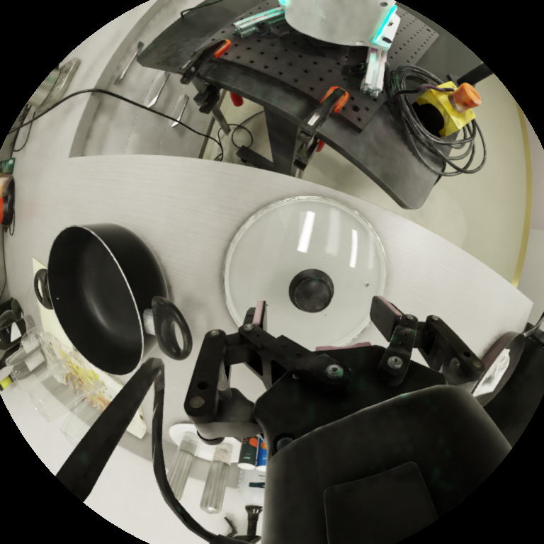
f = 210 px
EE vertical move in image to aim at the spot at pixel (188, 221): up
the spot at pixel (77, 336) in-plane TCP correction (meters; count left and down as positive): (+0.41, +0.12)
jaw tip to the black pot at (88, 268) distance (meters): 0.43
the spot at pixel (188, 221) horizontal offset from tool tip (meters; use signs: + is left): +0.17
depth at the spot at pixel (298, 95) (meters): 0.21
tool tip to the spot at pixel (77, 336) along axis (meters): 0.04
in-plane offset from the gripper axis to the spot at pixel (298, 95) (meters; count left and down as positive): (+0.01, -0.24)
